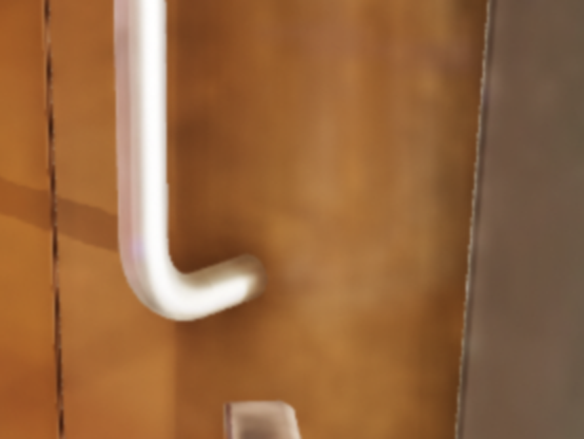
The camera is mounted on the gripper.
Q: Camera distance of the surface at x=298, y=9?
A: 10.1 inches
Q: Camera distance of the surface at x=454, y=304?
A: 9.7 inches
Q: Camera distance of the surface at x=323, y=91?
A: 10.1 inches
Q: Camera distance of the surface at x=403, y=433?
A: 10.3 inches
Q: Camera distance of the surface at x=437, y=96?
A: 9.5 inches
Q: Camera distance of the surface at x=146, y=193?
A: 9.6 inches
